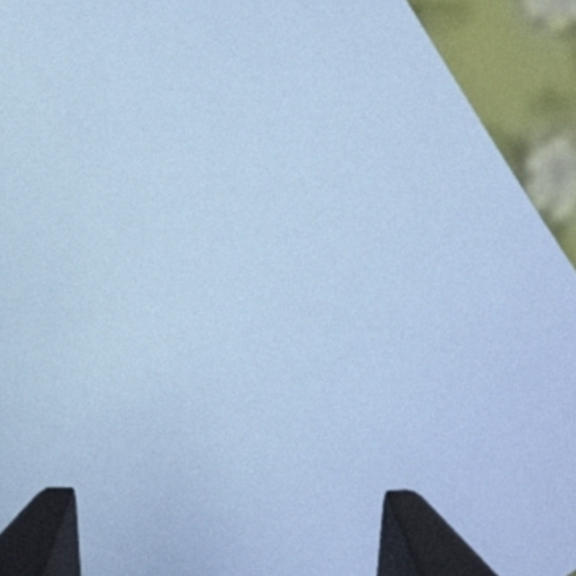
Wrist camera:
- Tell me the distance from the viewpoint to the surface at x=322, y=494.
- Roughly 25.1 centimeters
- depth of the surface at x=192, y=481
- Roughly 24.6 centimeters
- In this picture, how far from the camera is the surface at x=456, y=182?
- Roughly 26.5 centimeters
- camera to the surface at x=151, y=128 distance pls
- Roughly 25.3 centimeters
